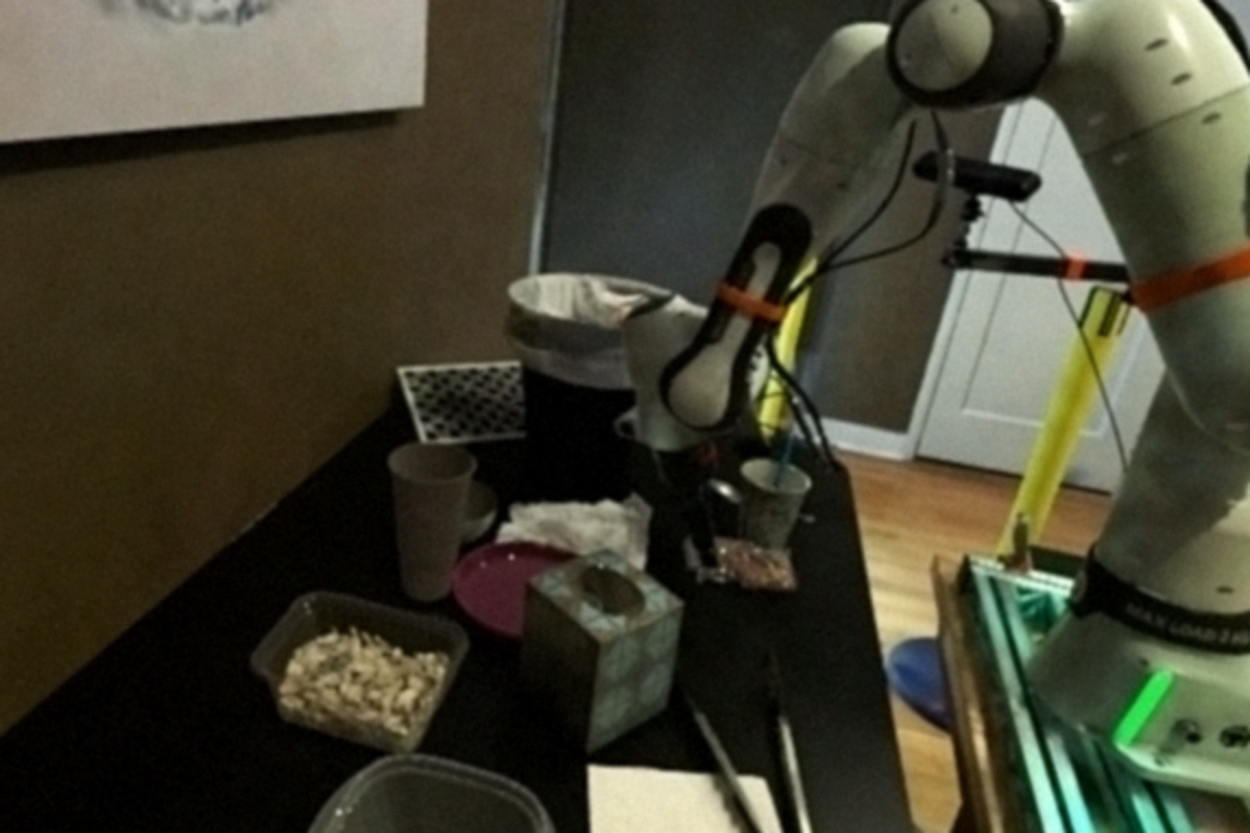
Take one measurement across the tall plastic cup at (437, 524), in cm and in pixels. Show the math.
Actual size ~ 18.4 cm
Opposite edges: (429, 441), (445, 595)
Size in pixels = sqrt((445 - 429)**2 + (595 - 441)**2) = 155 px
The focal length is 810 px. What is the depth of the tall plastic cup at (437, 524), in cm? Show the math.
Distance from the camera = focal length * actual size / size in pixels = 810 * 18.4 / 155 = 96.2 cm
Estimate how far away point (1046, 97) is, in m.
0.63
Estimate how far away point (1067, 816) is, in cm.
64.1
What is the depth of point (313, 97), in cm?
96.9
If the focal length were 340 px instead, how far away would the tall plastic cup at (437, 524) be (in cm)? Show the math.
Distance from the camera = focal length * actual size / size in pixels = 340 * 18.4 / 155 = 40.4 cm
